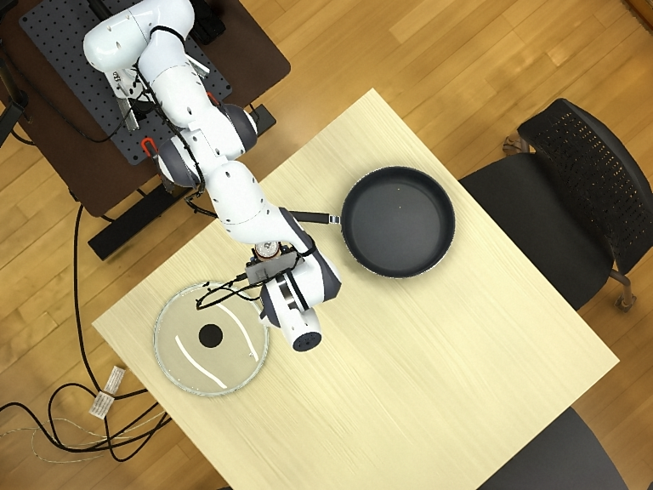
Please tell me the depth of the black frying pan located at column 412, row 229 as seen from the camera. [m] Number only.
4.55
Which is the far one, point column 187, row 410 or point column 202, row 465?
point column 202, row 465
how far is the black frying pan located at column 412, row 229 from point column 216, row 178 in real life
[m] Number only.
0.80
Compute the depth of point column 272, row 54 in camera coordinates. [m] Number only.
4.48
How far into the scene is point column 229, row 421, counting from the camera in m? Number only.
4.45
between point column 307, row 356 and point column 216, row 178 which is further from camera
point column 307, row 356
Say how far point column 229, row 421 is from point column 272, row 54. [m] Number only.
0.89
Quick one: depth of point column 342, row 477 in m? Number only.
4.43
